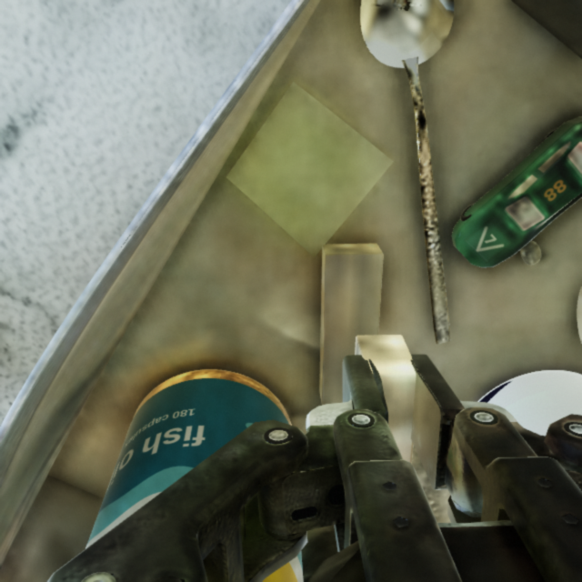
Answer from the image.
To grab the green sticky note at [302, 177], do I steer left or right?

Left

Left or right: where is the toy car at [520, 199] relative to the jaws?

Right

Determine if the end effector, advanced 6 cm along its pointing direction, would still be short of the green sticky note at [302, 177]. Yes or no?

Yes

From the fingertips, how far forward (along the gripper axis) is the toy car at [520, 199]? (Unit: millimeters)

74 mm

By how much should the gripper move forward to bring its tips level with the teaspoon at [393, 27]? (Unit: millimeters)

78 mm

